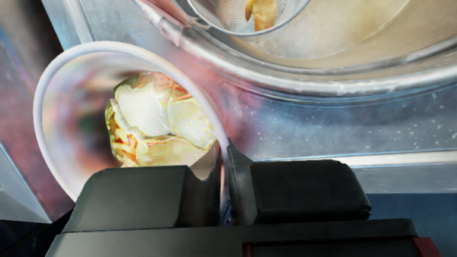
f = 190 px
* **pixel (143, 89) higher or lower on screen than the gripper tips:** Higher.
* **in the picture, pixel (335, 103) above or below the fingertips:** Above.
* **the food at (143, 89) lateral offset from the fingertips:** 6.6 cm to the left.
